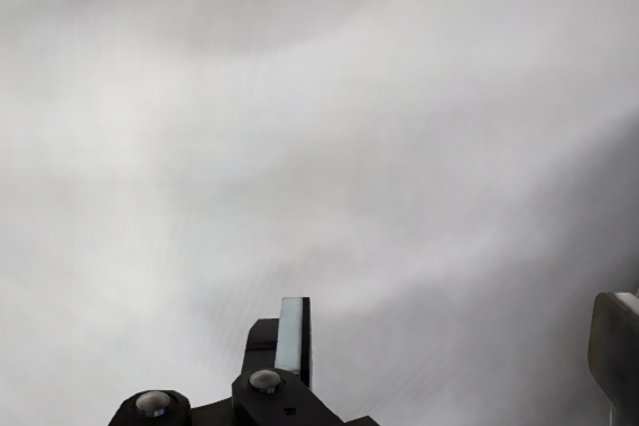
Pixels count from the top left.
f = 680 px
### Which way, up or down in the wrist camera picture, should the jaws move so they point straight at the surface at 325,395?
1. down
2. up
1

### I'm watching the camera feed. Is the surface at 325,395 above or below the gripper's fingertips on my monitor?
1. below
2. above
1

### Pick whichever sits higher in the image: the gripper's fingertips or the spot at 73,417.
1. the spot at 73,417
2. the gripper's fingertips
2

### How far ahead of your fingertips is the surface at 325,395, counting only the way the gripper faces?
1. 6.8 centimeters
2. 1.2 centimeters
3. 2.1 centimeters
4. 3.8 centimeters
1

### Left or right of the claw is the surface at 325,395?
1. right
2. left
2

